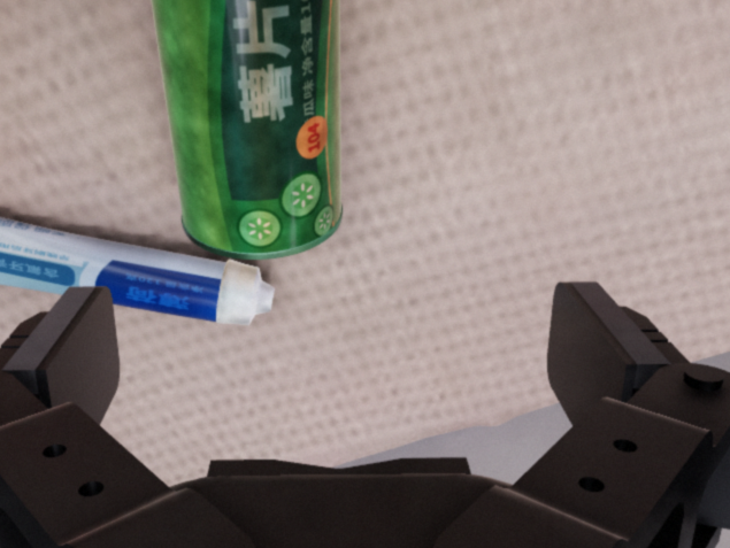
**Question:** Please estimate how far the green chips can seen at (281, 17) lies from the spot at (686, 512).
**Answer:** 208 mm

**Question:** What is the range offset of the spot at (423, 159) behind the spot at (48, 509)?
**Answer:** 286 mm

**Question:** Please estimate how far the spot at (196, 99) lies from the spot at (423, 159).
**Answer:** 123 mm

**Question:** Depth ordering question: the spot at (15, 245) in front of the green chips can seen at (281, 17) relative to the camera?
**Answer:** No

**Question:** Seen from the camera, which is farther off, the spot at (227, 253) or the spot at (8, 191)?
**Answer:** The spot at (8, 191)

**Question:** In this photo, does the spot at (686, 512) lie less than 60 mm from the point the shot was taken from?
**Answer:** No

